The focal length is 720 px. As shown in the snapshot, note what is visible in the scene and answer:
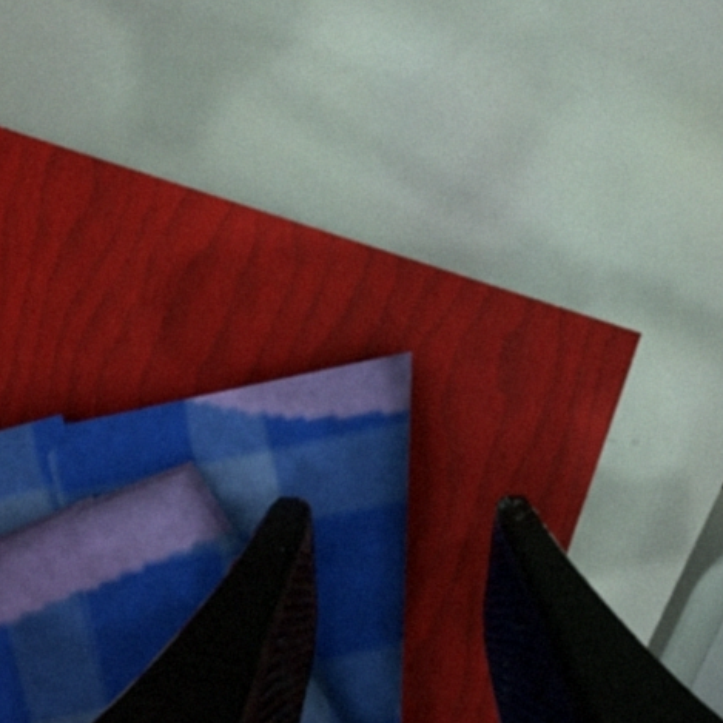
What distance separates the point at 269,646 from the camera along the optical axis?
0.084 meters

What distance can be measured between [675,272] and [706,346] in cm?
2.4

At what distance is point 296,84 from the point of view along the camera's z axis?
21.3 centimetres

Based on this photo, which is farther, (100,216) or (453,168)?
(453,168)

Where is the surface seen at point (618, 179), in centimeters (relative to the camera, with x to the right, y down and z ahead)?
(7.6, -5.4, 20.8)

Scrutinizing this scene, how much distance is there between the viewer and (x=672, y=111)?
20.5cm

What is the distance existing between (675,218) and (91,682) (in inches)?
7.40

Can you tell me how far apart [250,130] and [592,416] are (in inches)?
5.30

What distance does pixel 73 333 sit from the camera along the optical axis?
14.4 cm

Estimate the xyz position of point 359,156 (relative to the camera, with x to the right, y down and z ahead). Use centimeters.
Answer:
(0.0, -6.1, 21.3)

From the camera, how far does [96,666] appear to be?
0.134 metres

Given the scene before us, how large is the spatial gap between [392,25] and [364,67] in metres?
0.014

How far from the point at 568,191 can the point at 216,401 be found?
128 millimetres

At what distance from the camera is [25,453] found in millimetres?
137

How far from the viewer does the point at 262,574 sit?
0.301 feet

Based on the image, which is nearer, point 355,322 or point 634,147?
point 355,322

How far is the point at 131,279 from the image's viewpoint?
142 mm

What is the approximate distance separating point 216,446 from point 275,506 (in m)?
0.030

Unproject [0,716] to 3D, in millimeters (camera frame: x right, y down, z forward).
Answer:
(-65, 64, 136)

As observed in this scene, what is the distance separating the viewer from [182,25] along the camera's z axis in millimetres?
214

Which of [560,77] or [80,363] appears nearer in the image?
[80,363]
